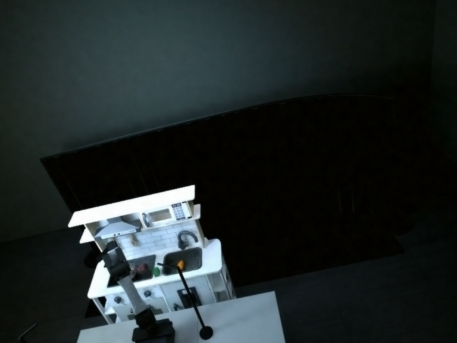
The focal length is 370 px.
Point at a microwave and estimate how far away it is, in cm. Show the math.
Pixel: (178, 209)
Edge pixels: (142, 219), (188, 209)
Size in the image = sqrt((188 - 142)^2 + (219 - 209)^2) = 47 px
Actual size ≈ 25.8 cm
Distance from the camera = focal length * actual size / size in the image = 370 * 25.8 / 47 = 203.1 cm
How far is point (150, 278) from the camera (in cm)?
210.3
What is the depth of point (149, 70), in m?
2.947
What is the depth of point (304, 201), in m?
3.063
